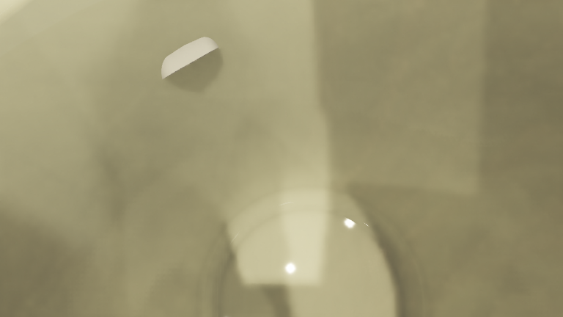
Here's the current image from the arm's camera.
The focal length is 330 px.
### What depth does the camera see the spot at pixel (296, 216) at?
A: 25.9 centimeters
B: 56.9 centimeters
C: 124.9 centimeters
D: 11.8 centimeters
D: 11.8 centimeters

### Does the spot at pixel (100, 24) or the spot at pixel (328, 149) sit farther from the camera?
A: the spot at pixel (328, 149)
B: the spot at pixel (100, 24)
A: the spot at pixel (328, 149)

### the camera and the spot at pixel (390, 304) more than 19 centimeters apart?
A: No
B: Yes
A: No

